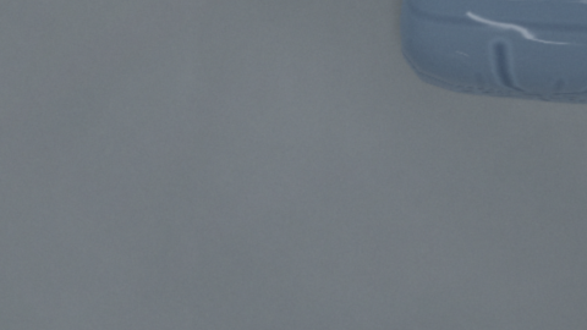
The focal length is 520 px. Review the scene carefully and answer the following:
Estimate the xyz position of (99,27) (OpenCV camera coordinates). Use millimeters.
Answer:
(-65, -47, 177)

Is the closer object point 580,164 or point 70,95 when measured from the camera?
point 580,164

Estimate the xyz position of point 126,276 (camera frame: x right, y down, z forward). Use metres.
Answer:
(-0.057, 0.038, 0.181)

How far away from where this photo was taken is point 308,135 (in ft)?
0.523

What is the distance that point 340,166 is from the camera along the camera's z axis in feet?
0.517

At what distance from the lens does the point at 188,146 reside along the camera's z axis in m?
0.171

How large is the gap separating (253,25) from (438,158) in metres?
0.070

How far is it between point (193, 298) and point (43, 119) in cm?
8.2

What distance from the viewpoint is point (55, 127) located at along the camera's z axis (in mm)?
184

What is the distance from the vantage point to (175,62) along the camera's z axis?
170mm

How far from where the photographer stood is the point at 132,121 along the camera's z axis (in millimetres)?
176

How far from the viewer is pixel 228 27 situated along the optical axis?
0.164 meters

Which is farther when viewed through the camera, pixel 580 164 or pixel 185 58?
pixel 185 58

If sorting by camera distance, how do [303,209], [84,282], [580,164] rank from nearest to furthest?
[580,164] < [303,209] < [84,282]

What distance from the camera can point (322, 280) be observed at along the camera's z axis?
162 mm

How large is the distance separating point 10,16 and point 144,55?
0.180 feet

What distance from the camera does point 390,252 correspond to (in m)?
0.155

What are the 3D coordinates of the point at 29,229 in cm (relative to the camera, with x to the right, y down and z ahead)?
(-9.4, 2.3, 19.0)

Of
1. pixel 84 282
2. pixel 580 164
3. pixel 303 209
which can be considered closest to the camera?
pixel 580 164

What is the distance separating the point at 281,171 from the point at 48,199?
0.285 feet

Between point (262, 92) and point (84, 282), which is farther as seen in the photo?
point (84, 282)

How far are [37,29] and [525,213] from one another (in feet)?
0.561

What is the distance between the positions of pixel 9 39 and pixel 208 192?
0.092m
